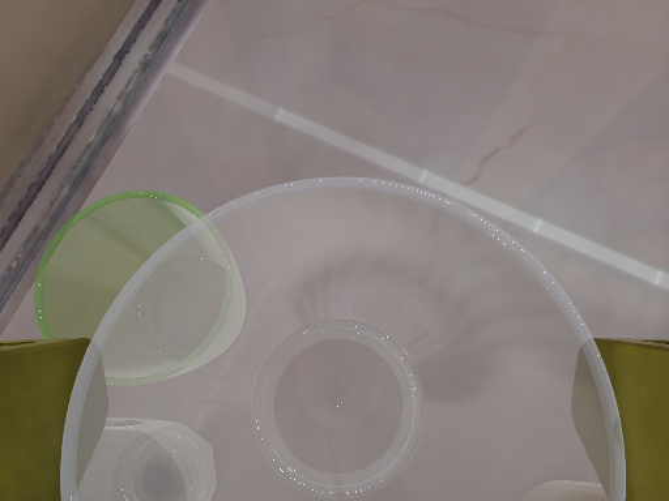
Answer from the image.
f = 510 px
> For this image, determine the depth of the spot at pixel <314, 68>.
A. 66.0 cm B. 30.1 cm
B. 30.1 cm
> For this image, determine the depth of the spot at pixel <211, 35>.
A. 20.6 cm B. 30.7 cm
B. 30.7 cm
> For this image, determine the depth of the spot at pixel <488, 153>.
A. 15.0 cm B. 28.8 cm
B. 28.8 cm
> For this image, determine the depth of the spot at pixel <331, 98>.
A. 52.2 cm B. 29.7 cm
B. 29.7 cm
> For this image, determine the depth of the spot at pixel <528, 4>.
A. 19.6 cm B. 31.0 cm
B. 31.0 cm
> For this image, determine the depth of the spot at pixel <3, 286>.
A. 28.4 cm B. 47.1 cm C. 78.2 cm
A. 28.4 cm
